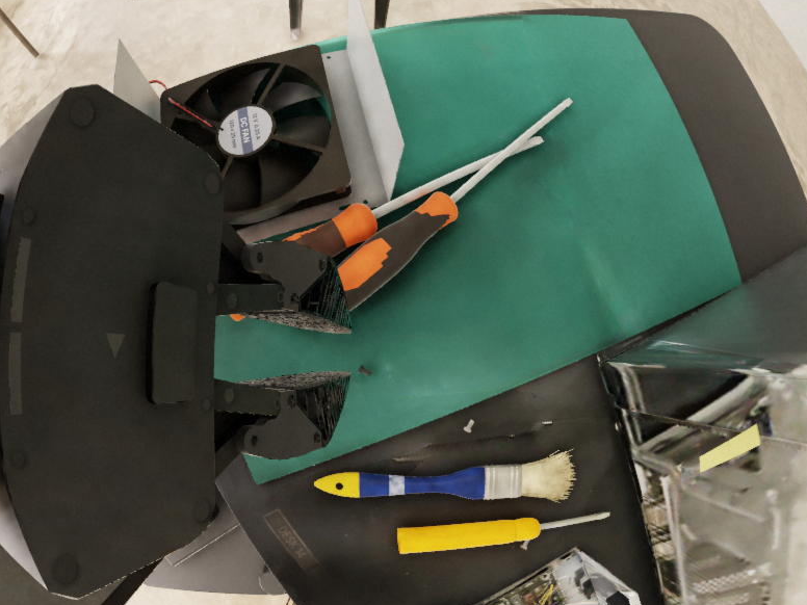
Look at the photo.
jaw alignment to the blue handled brush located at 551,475 (cm; positive means left and down): [-11.3, +8.8]
the grey metal cover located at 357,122 z-depth (cm): 25.9
Euclidean distance to the yellow handled screwdriver located at 440,538 from fingertips (cm): 14.4
measured depth of the blue handled brush (cm): 28.6
point 646,64 depth estimate (cm): 33.2
distance from camera to point 330,451 (cm): 25.4
fingertip line-up move for point 554,313 (cm; positive means left and down): [-11.4, -2.9]
left or right from the fingertips to point 330,451: left
